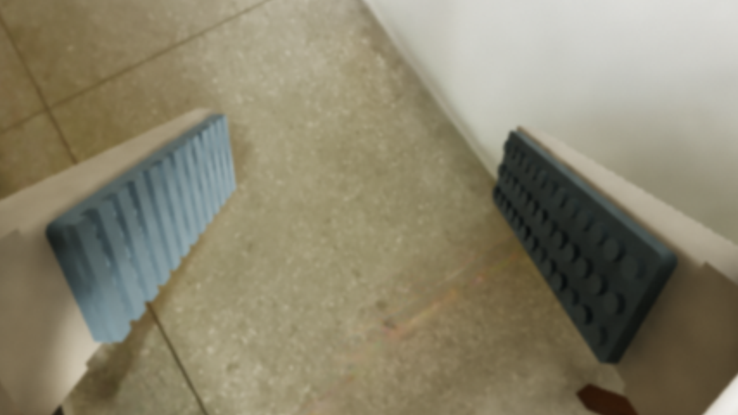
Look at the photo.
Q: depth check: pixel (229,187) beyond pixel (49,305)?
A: yes
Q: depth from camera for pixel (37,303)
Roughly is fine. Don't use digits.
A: four centimetres
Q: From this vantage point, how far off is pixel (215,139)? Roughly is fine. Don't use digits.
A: eight centimetres
